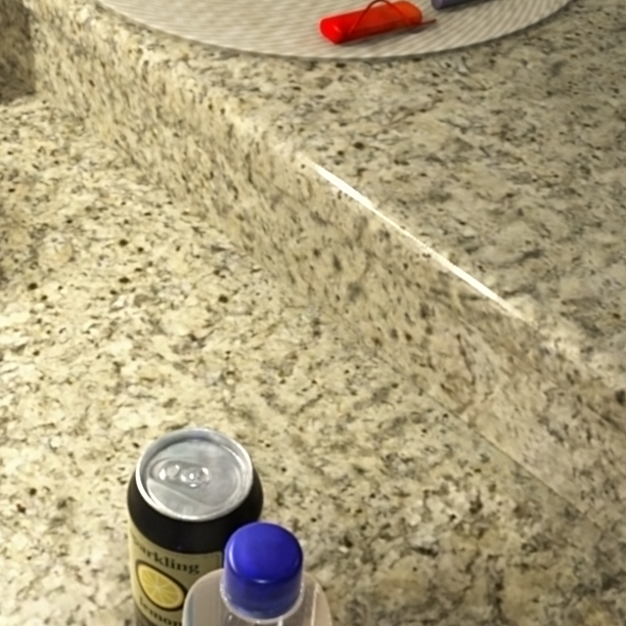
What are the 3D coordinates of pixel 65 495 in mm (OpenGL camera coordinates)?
(-146, -108, -685)

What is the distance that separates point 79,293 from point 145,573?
0.30 m

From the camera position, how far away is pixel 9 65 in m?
1.02

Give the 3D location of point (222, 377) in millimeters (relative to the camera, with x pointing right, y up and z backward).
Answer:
(-59, -42, -765)

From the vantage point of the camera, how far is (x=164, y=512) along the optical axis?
1.737 feet

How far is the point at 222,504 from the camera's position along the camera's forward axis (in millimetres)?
540

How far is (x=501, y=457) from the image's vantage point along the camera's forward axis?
732mm

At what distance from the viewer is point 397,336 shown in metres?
0.76

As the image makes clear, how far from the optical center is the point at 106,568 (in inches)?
25.59

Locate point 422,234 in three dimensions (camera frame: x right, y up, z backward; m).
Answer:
(0.064, 0.046, -0.704)

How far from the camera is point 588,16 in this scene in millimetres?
908

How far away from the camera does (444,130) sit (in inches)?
30.88

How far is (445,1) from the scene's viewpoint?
2.904ft

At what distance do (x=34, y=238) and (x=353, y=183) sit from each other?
260 mm
